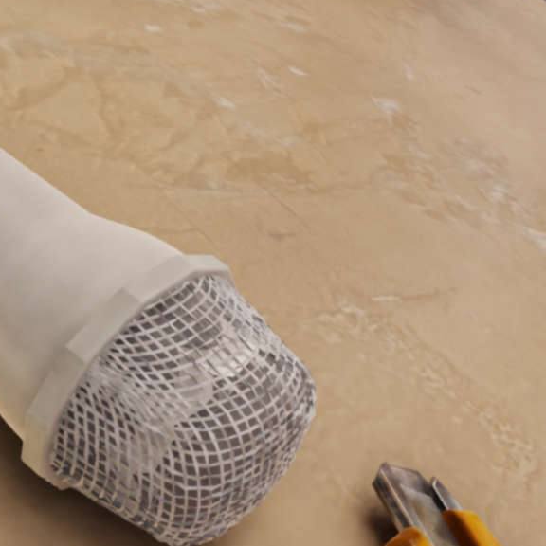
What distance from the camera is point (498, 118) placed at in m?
0.527

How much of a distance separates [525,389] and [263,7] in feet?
0.895

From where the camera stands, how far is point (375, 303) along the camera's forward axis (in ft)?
0.983

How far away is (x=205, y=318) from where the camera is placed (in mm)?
172

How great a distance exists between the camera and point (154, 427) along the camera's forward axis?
0.533ft

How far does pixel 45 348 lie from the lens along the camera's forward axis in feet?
0.553

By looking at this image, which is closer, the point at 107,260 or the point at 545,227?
the point at 107,260

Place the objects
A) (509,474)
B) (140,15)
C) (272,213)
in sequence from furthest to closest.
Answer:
(140,15) → (272,213) → (509,474)

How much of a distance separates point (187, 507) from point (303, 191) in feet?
0.627

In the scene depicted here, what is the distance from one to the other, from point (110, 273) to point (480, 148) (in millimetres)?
329

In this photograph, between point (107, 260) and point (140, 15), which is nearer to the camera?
point (107, 260)

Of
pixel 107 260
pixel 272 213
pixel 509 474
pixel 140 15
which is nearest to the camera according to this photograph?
pixel 107 260

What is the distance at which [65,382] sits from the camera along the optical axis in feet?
0.538

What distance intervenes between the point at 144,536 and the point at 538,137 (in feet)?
1.323

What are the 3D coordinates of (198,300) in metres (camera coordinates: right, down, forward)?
(-0.013, 0.005, 0.173)

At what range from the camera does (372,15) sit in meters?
0.581

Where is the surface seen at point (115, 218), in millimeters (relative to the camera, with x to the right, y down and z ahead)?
(-43, -15, 274)

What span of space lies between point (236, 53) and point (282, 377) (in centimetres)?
27.8

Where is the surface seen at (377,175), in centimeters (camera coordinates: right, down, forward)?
(4.1, -3.8, 38.3)

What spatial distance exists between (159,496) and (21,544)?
0.096 ft

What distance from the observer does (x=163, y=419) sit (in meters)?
0.162

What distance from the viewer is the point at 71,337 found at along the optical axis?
0.549 feet

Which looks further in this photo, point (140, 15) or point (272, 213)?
point (140, 15)
